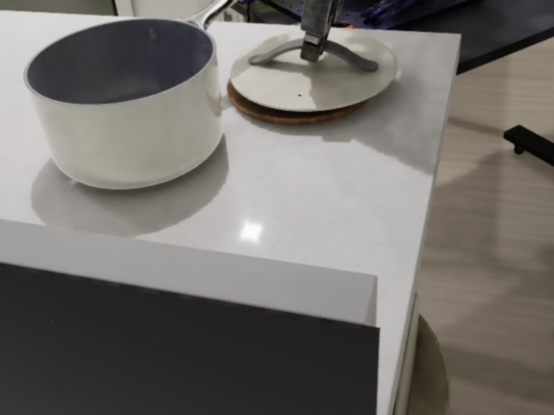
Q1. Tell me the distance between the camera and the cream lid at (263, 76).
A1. ~830 millimetres

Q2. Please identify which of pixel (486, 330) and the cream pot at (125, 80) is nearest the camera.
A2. the cream pot at (125, 80)

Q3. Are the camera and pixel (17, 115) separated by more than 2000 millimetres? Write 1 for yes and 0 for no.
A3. 0

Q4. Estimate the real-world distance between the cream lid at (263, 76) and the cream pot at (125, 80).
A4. ~165 millimetres

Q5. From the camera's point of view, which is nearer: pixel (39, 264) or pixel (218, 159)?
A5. pixel (39, 264)

